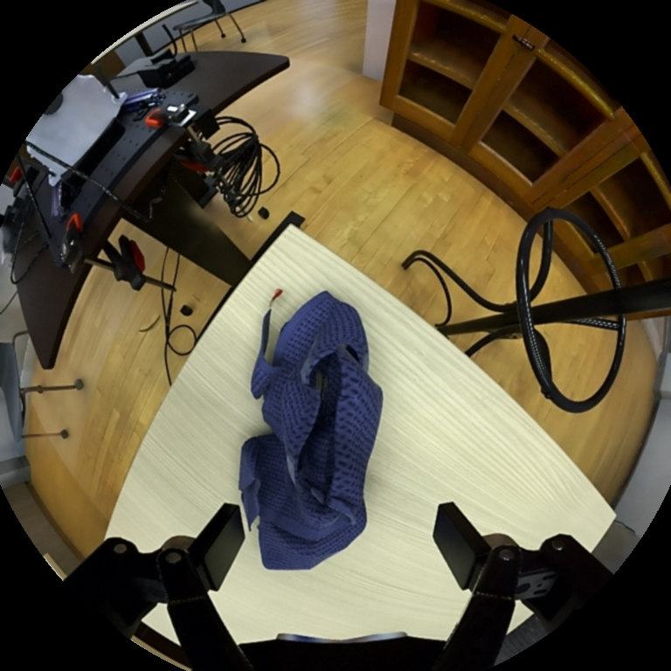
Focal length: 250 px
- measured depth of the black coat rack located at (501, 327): 19 in
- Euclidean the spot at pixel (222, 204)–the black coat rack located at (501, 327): 46 in
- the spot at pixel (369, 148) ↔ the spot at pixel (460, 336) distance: 38 in
